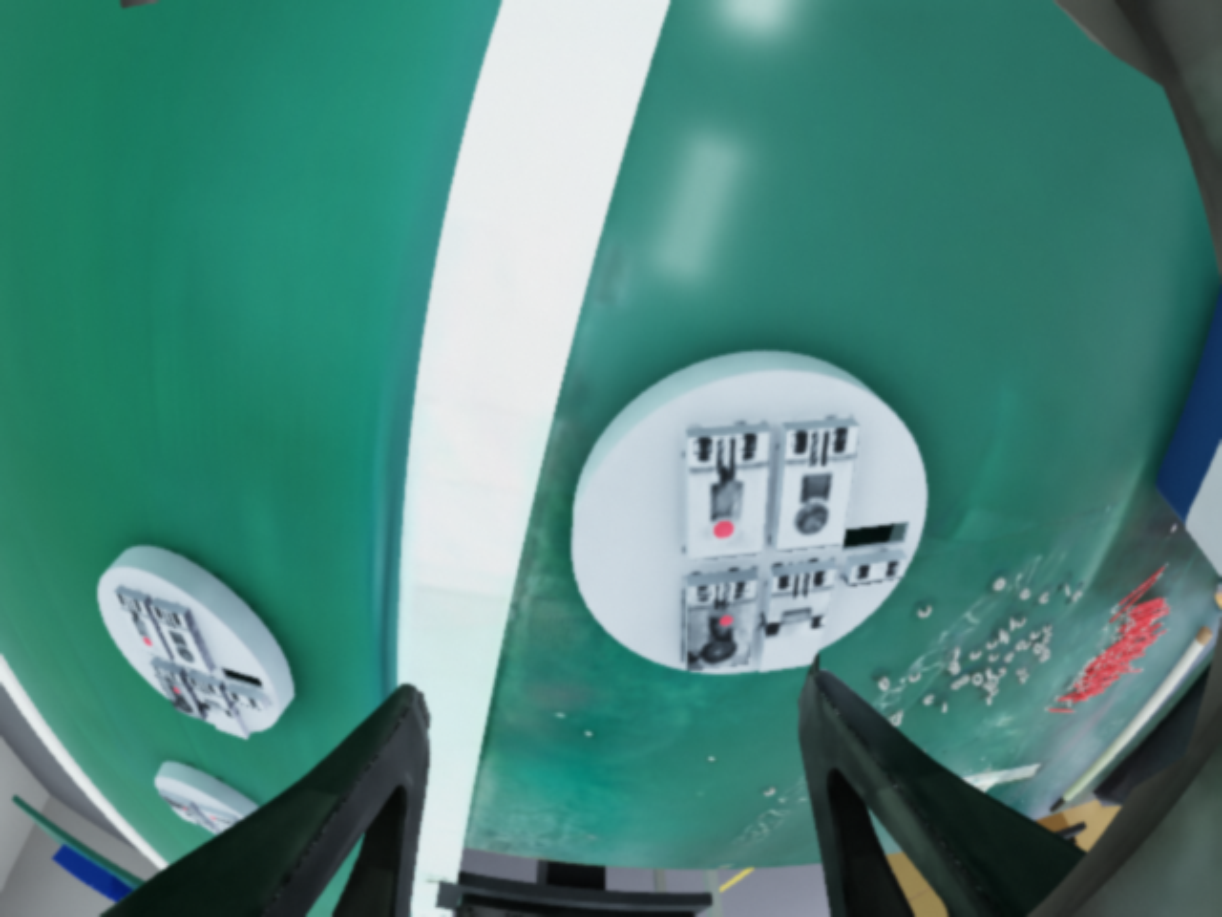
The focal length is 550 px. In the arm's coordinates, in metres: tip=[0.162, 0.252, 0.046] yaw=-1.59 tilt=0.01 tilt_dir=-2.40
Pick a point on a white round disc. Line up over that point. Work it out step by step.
White round disc: at (665, 530)
Going straight down, the gripper lands at: (610, 542)
Offset right in the picture ≈ 0.015 m
Offset up in the picture ≈ 0.004 m
Picture right, in the arm's axes = (cos(yaw), sin(yaw)) = (cos(-1.59), sin(-1.59)) = (-0.019, -1.000)
Picture up, in the arm's axes = (-sin(yaw), cos(yaw)) = (1.000, -0.019)
Move = offset right * picture right + offset up * picture up = 0.015 * (-0.019, -1.000) + 0.004 * (1.000, -0.019) = (0.004, -0.015) m
New position = tip + move = (0.162, 0.252) + (0.004, -0.015) = (0.166, 0.237) m
Length of the move = sqrt(0.004^2 + (-0.015)^2) = 0.016 m
Lined up before the move (within 0.02 m)? 0.016 < 0.02, so yes
